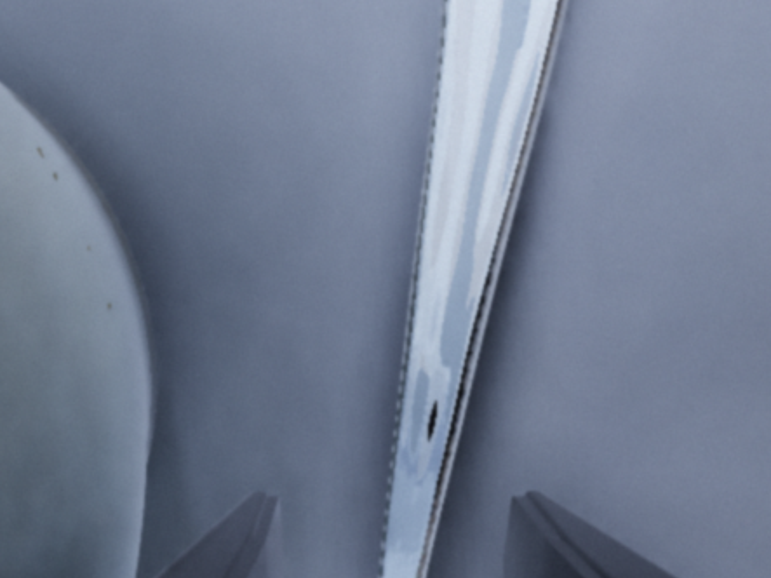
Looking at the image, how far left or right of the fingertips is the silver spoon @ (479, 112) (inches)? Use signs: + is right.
0.4
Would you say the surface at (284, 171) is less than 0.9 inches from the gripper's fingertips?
No
